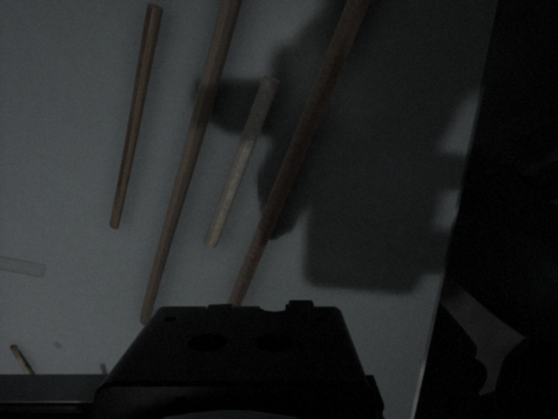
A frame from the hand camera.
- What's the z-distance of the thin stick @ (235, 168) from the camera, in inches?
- 6.7 in
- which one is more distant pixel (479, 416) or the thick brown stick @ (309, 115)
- Pixel (479, 416)
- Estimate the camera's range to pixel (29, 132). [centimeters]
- 18.0 cm
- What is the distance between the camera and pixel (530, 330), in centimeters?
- 29.0 cm
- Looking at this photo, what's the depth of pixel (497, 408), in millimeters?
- 350 mm
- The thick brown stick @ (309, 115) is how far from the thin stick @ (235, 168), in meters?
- 0.037 m
